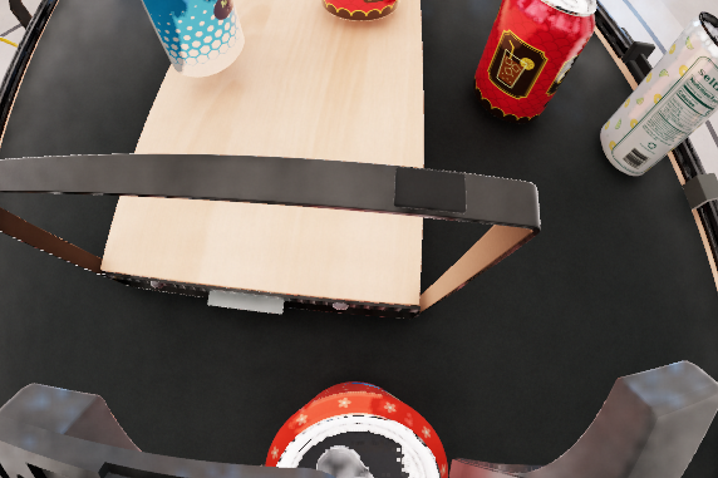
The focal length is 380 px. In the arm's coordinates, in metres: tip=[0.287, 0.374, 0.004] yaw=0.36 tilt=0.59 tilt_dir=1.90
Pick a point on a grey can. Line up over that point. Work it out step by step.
Grey can: at (708, 78)
Going straight down, the gripper lands at: (359, 441)
Gap right in the image: about 0.229 m
Gap up in the image: about 0.189 m
Image right, in the arm's axes = (cos(yaw), sin(yaw)) = (cos(0.36), sin(0.36)) = (0.936, 0.352)
Image up, in the arm's axes = (-sin(yaw), cos(yaw)) = (-0.352, 0.936)
Move = gap right * image right + gap up * image up = 0.229 * (0.936, 0.352) + 0.189 * (-0.352, 0.936) = (0.148, 0.258) m
New position = tip + move = (0.287, 0.374) + (0.148, 0.258) = (0.435, 0.632) m
Length of the move = sqrt(0.148^2 + 0.258^2) = 0.297 m
Already lined up (within 0.02 m)? 0.297 >= 0.02, so no
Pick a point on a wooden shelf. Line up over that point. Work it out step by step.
Wooden shelf: at (285, 128)
Going straight down, the gripper lands at: (359, 441)
Gap right in the image: about -0.042 m
Gap up in the image: about 0.192 m
Image right, in the arm's axes = (cos(yaw), sin(yaw)) = (cos(0.36), sin(0.36)) = (0.936, 0.352)
Image up, in the arm's axes = (-sin(yaw), cos(yaw)) = (-0.352, 0.936)
Move = gap right * image right + gap up * image up = -0.042 * (0.936, 0.352) + 0.192 * (-0.352, 0.936) = (-0.107, 0.165) m
New position = tip + move = (0.287, 0.374) + (-0.107, 0.165) = (0.180, 0.539) m
Length of the move = sqrt((-0.107)^2 + 0.165^2) = 0.197 m
Already lined up (within 0.02 m)? 0.197 >= 0.02, so no
